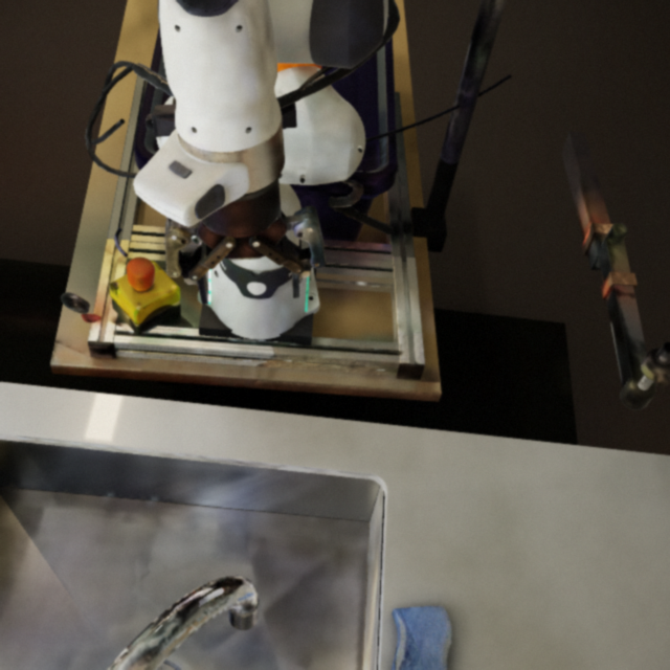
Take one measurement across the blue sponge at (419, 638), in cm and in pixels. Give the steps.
Actual size ~ 6.5 cm
Edges: (397, 638), (451, 638)
Size in the image = 451 - 397 = 54 px
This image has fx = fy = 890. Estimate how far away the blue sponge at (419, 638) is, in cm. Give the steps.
Depth = focal length * actual size / size in the image = 890 * 6.5 / 54 = 107.1 cm
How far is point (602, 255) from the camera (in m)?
1.08
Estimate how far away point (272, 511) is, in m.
1.33
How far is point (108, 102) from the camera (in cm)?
168.9
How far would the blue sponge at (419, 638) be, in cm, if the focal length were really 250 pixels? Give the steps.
Depth = focal length * actual size / size in the image = 250 * 6.5 / 54 = 30.1 cm
